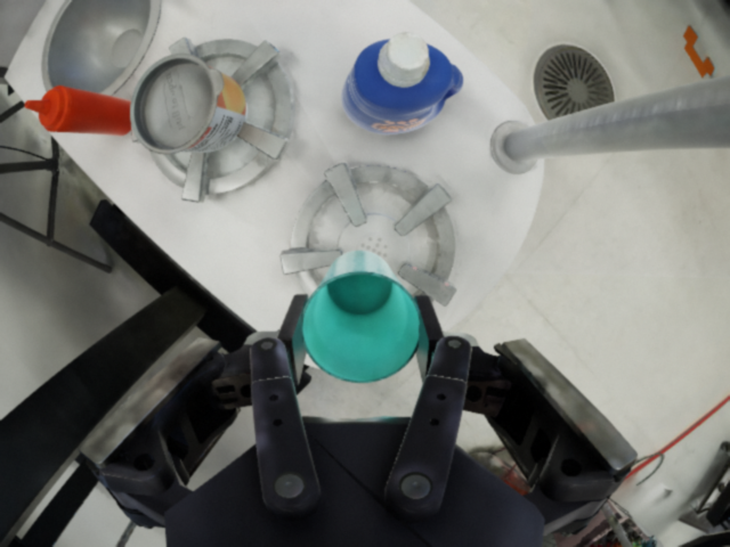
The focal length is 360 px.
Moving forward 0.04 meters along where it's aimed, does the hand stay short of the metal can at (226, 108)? Yes
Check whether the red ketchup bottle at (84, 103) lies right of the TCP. No
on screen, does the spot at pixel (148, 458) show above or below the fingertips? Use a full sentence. The spot at pixel (148, 458) appears below the fingertips in the picture.
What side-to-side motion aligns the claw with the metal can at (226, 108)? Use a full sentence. With respect to the gripper tips, the lateral displacement of the metal can at (226, 108) is 0.088 meters to the left.
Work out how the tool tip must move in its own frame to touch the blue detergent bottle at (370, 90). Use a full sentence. Using the gripper's own axes, the move from the fingertips to the blue detergent bottle at (370, 90) is 0.004 meters to the right, 0.100 meters up and 0.056 meters forward.
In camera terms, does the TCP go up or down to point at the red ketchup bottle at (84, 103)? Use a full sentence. To point right at the red ketchup bottle at (84, 103), the image-frame shift for the gripper is up.
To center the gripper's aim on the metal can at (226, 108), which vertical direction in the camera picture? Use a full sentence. In the wrist camera frame, the gripper points at the metal can at (226, 108) by going up.
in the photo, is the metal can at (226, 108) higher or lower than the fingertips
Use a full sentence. In the photo, the metal can at (226, 108) appears higher than the fingertips.
